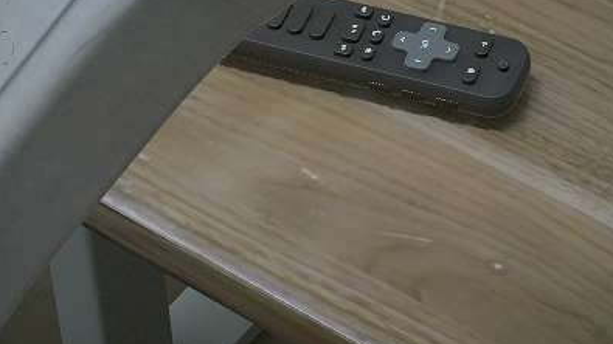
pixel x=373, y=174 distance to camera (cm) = 100
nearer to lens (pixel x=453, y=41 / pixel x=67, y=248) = pixel x=453, y=41
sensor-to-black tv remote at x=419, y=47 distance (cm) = 102
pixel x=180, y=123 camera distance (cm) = 103
